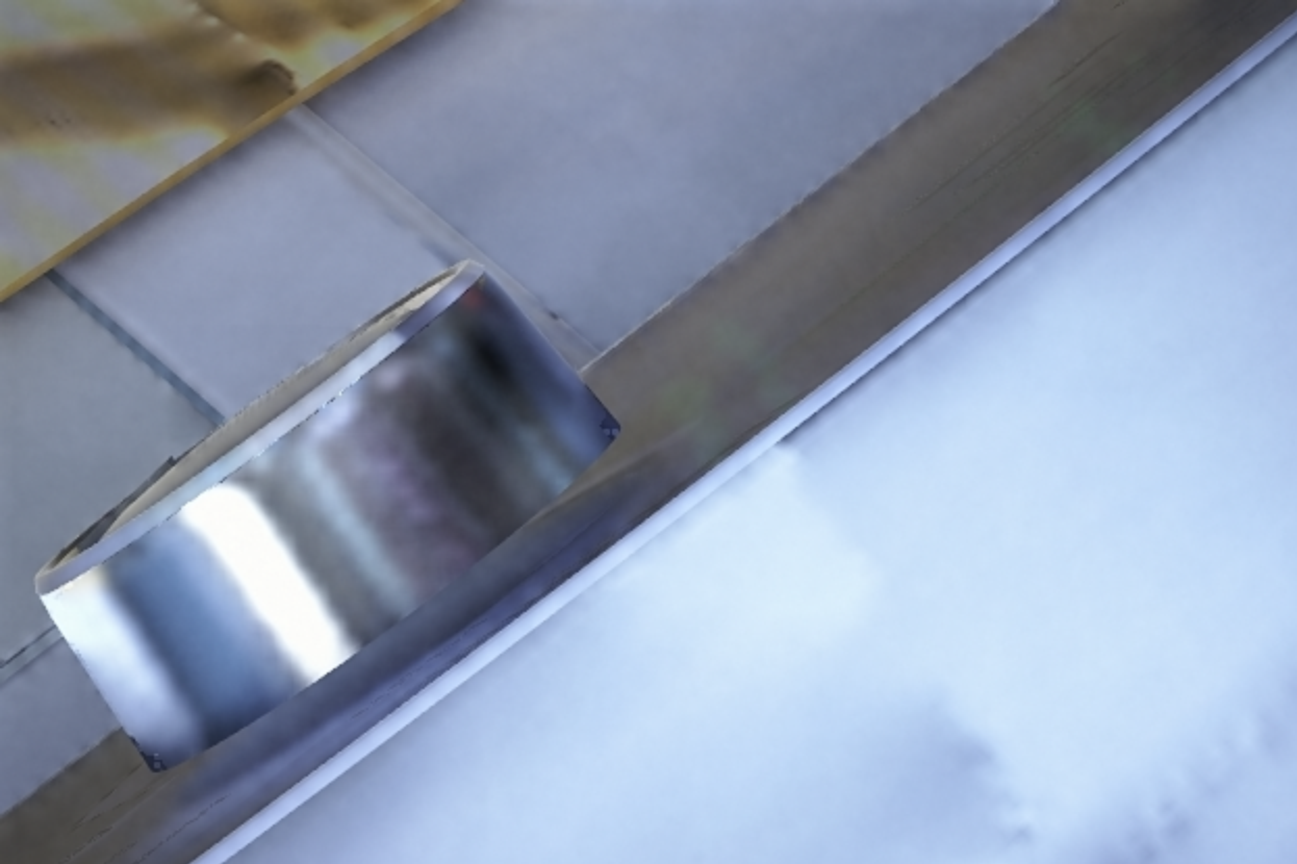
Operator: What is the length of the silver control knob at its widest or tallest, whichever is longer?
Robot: 0.051 metres
